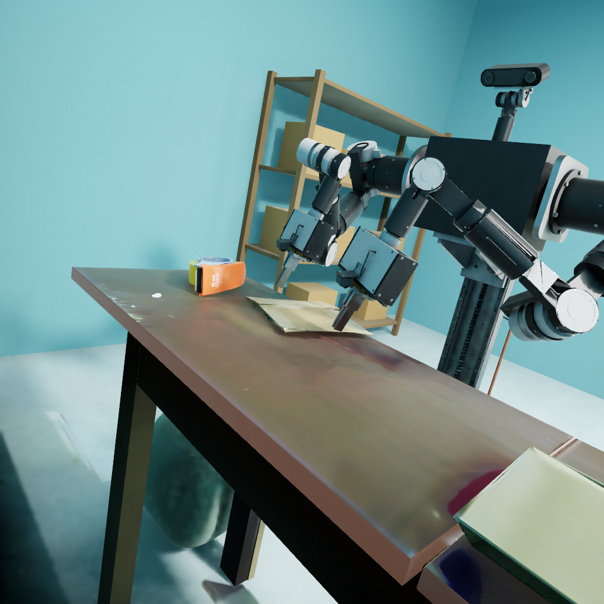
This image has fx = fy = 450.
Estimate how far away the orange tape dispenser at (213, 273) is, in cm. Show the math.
Physical size ≈ 12.9 cm
Opposite edges: (188, 278), (245, 268)
Apparent size = √((245 - 188)² + (278 - 268)²) = 58 px
Depth = focal length × physical size / apparent size = 450 × 12.9 / 58 = 100.1 cm
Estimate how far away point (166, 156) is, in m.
2.294
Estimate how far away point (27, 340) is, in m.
2.111
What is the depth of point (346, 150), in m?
2.688
